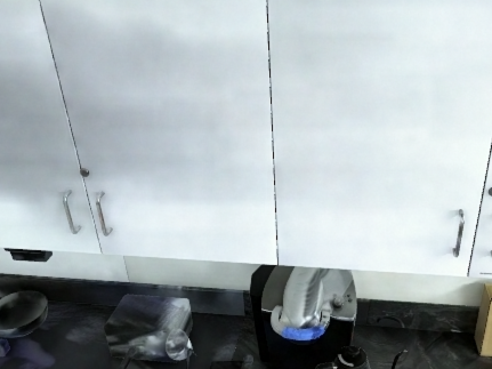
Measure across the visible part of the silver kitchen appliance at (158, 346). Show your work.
True size ≈ 26.7 cm
Edge pixels: (108, 344), (192, 348)
Size in the image = √((192 - 108)² + (348 - 344)²) = 84 px
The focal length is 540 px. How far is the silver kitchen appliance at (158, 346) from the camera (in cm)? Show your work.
Distance from the camera = focal length × true size / size in the image = 540 × 26.7 / 84 = 171.6 cm
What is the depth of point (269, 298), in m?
1.489
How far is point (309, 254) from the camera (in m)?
1.301
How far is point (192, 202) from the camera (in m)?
1.272
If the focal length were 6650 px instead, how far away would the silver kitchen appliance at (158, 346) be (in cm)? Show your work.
Distance from the camera = focal length × true size / size in the image = 6650 × 26.7 / 84 = 2113.8 cm
